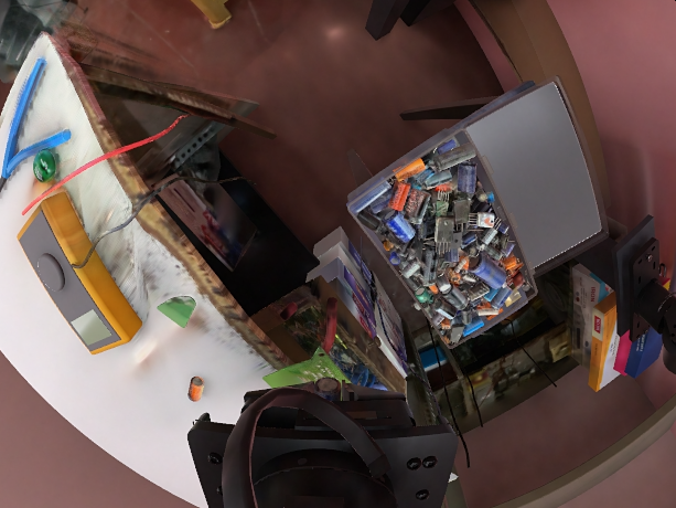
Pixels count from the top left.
For this image, determine the depth of the blue pliers seen at (31, 150).

about 14.3 centimeters

Tell me the distance between the camera and the orange multimeter seen at (78, 304).

about 17.8 centimeters

What's the range from the camera to the spot at (398, 208)?

about 24.7 centimeters

How far apart are the spot at (228, 205) and the orange multimeter seen at (78, 304) in real space, point to point?

about 56.0 centimeters

The spot at (78, 229) from the spot at (410, 3), distance?

about 89.8 centimeters

Work out which of the spot at (594, 264) and the spot at (410, 3) is closer to the camera.

the spot at (594, 264)

Estimate the camera's range to the spot at (598, 254).

about 40.0 centimeters

Depth of the spot at (228, 205) from the viewer?

about 71.1 centimeters

